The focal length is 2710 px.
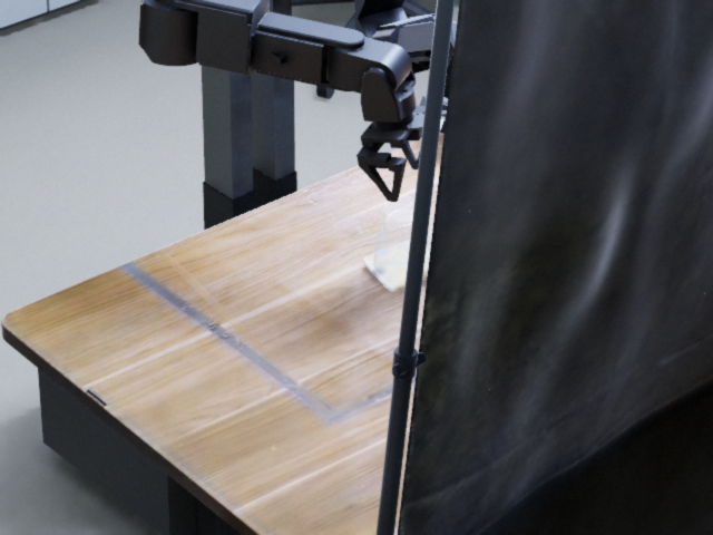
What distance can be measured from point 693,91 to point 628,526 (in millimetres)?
709

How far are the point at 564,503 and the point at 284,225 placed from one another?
2.264 ft

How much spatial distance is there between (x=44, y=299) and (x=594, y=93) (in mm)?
1009

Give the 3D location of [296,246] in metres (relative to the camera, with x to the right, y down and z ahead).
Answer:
(-0.088, -0.030, 3.977)

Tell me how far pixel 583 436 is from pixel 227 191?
1232 millimetres

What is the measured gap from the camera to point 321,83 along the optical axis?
3.786m

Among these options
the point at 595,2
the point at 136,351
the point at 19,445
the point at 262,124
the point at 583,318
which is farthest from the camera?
the point at 19,445

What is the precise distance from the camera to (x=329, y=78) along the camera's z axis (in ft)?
12.413

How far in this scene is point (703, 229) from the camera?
11.572 ft

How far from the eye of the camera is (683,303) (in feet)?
11.738

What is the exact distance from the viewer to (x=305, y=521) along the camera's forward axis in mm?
3445

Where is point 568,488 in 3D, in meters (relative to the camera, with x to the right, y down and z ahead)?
(0.280, 0.292, 3.579)

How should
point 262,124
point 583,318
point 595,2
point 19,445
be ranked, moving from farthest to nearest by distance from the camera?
point 19,445 > point 262,124 > point 583,318 > point 595,2

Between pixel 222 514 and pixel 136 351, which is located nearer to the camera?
pixel 222 514

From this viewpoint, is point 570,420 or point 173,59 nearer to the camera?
point 570,420

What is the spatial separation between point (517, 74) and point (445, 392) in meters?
0.423

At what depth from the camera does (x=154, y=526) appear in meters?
4.744

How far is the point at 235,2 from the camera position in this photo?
3.770 m

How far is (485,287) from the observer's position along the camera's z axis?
3211 millimetres

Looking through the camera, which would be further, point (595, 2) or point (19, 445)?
point (19, 445)

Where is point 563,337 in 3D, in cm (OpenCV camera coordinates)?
(25.8, 8.7, 337.7)

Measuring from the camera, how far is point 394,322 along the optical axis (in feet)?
12.518

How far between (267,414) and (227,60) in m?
0.515
